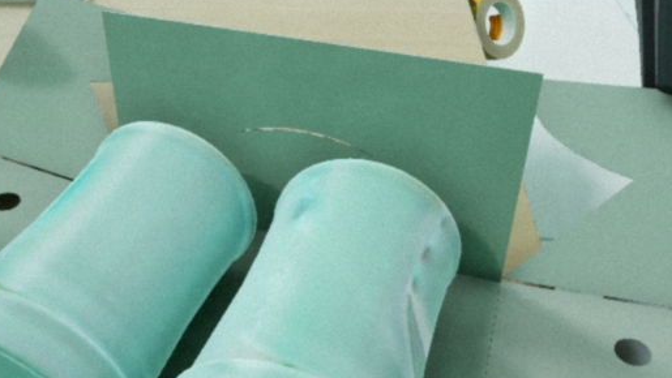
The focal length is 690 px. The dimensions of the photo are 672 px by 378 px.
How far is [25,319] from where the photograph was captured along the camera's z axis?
0.423 ft

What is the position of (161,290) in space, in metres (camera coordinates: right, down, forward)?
(-0.039, 0.023, 0.154)

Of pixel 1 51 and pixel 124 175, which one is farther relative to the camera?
pixel 1 51

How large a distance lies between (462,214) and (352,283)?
0.217ft

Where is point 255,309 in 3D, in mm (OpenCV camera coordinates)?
(-16, 24, 136)

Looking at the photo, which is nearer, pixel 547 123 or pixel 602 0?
pixel 547 123

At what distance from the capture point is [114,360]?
0.452 feet

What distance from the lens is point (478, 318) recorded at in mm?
194

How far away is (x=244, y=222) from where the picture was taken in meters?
0.187

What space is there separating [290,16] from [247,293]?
240 mm

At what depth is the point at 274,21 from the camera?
0.351 meters

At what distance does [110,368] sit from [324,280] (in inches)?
1.79

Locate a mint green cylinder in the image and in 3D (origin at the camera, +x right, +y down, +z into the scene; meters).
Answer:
(86, 261), at (-0.053, 0.015, 0.145)

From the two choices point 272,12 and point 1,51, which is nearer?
point 1,51

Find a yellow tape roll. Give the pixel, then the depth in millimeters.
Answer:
(510, 12), 412 millimeters

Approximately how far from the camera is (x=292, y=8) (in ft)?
1.193

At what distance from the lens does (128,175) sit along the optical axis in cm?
16.7

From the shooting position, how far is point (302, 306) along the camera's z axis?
13.3 centimetres

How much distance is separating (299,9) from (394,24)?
5.2 cm
